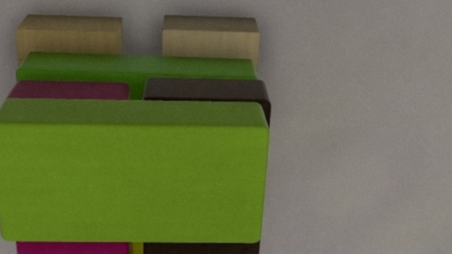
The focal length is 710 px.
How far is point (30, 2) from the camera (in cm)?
18.5
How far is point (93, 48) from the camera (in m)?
0.176
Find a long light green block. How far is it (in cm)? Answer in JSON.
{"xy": [110, 198], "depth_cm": 14.4}
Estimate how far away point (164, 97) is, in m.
0.151
